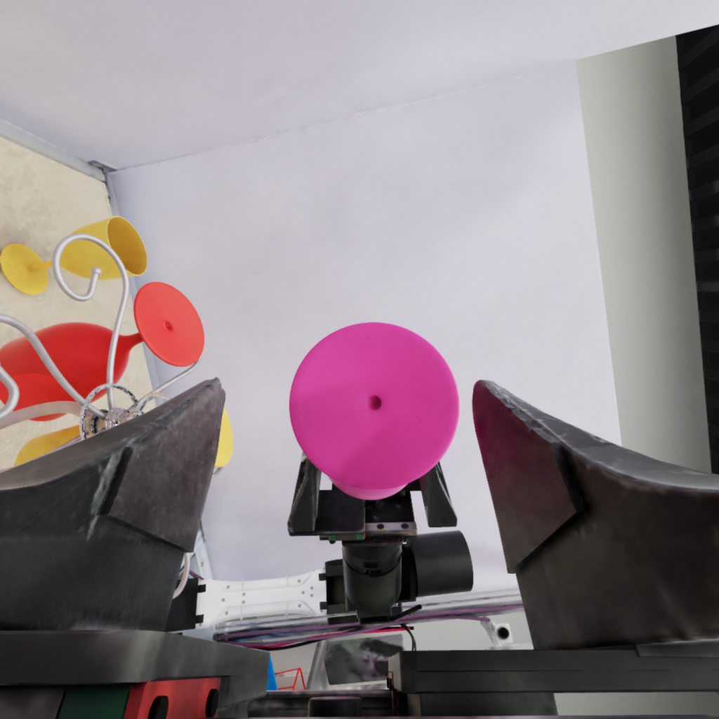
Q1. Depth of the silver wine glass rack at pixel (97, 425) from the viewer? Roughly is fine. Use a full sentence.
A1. The picture puts the silver wine glass rack at pixel (97, 425) at a depth of 11 inches.

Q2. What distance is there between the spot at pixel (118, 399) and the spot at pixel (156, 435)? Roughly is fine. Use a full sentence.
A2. The vector from the spot at pixel (118, 399) to the spot at pixel (156, 435) has a length of 30 inches.

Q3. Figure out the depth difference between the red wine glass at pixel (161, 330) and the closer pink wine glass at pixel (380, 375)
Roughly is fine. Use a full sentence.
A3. Taking the pink wine glass at pixel (380, 375) as the reference, the red wine glass at pixel (161, 330) is farther away by 6 inches.

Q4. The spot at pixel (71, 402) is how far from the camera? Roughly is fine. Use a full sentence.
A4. The range from the camera to the spot at pixel (71, 402) is 13 inches.

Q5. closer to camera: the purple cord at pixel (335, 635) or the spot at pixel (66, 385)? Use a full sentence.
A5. Measured from the camera, the closer of the purple cord at pixel (335, 635) and the spot at pixel (66, 385) is the spot at pixel (66, 385).

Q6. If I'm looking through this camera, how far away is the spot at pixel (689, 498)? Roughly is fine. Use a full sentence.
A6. The spot at pixel (689, 498) is at a depth of 2 inches.

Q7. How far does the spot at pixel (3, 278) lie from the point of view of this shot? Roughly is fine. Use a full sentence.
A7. The picture puts the spot at pixel (3, 278) at a depth of 23 inches.

